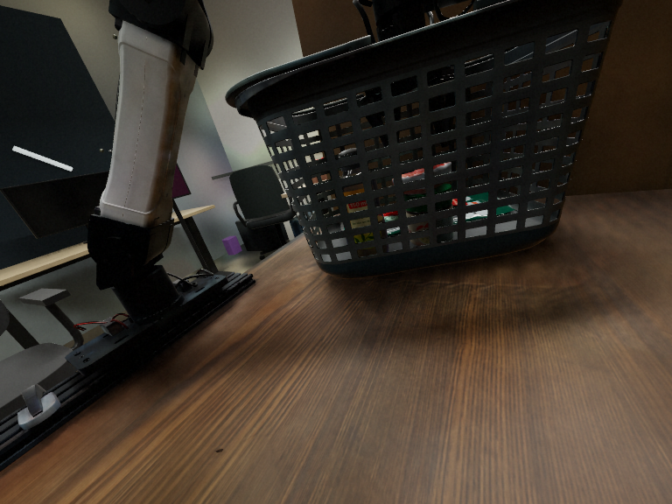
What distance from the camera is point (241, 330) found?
0.34 meters

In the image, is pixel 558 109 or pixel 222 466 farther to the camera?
pixel 558 109

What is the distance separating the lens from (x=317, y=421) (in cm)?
20.0

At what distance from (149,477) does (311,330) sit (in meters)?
0.18

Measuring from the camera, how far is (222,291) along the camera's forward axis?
430mm

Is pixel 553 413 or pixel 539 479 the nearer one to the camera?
pixel 539 479

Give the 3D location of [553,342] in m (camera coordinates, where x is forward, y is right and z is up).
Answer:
(0.213, 0.189, -0.079)

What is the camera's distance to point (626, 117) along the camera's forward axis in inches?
16.24

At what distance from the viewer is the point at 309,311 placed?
13.52 inches

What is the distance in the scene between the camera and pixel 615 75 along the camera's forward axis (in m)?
0.40

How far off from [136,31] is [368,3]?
0.25 m

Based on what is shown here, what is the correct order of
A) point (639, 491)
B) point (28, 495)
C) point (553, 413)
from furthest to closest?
1. point (28, 495)
2. point (553, 413)
3. point (639, 491)

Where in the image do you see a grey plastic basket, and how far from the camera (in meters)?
(536, 39), 0.227 meters

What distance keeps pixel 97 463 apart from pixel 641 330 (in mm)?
475

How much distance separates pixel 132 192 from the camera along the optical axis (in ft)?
0.92

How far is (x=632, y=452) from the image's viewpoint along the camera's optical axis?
0.14m

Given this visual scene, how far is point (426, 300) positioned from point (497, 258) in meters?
0.14

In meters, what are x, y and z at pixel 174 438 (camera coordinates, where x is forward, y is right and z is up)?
(0.216, -0.142, -0.164)
